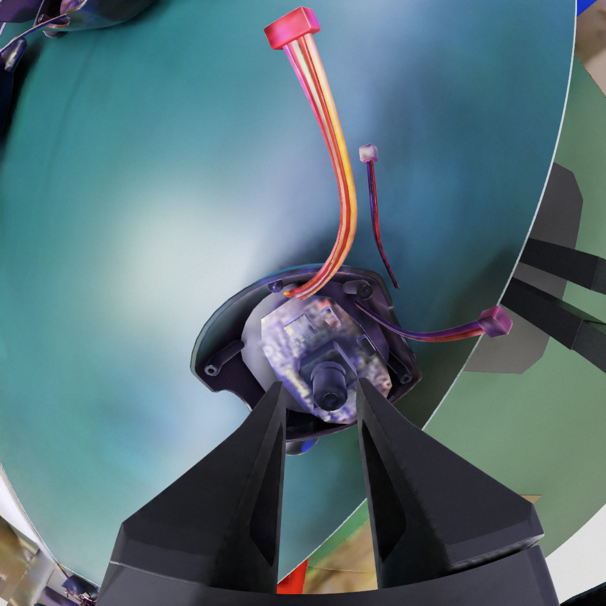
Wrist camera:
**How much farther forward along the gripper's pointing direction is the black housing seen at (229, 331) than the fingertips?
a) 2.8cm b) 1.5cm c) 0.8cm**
a

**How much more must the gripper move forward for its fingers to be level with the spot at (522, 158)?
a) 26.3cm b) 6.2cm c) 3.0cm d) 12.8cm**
b

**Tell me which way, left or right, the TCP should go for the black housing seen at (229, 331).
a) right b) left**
b

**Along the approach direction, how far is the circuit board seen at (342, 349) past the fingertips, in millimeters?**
18mm.

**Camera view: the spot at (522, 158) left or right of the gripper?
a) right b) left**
a

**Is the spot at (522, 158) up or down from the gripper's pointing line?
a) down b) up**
b

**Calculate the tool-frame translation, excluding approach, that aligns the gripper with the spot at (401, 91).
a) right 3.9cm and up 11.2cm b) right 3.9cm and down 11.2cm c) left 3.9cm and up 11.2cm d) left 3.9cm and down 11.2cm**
a

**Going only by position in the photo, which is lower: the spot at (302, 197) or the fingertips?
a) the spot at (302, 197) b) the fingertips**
b

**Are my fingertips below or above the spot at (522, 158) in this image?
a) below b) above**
a

